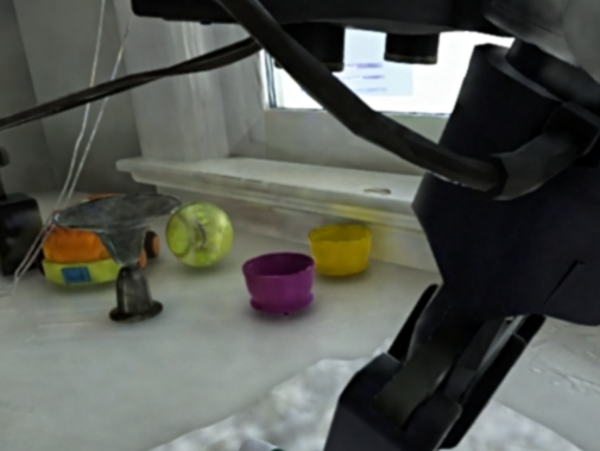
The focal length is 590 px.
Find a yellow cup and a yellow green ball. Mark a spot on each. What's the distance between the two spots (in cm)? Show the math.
Yellow cup: pixel (351, 245), depth: about 52.0 cm
Yellow green ball: pixel (203, 235), depth: about 54.9 cm
Offset across the image: about 13.8 cm
Depth offset = 54.9 - 52.0 = 2.9 cm
Straight-line distance = sqrt(offset across the image^2 + depth offset^2) = sqrt(13.8^2 + 2.9^2) = 14.1 cm
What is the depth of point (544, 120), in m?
0.131
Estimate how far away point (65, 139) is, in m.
0.913
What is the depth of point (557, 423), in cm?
32.4
